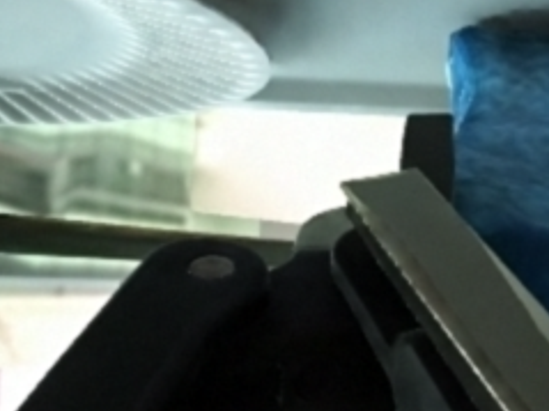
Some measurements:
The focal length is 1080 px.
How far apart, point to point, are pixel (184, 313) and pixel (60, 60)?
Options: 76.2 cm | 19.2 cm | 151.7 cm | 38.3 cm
19.2 cm
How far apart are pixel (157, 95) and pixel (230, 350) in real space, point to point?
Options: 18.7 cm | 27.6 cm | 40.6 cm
18.7 cm
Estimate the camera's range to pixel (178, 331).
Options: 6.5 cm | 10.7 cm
10.7 cm
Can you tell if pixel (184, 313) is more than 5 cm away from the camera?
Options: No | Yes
Yes
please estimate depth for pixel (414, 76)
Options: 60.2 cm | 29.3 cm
29.3 cm
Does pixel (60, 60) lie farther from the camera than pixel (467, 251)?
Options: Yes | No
Yes
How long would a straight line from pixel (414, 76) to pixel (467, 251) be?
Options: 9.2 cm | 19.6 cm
19.6 cm
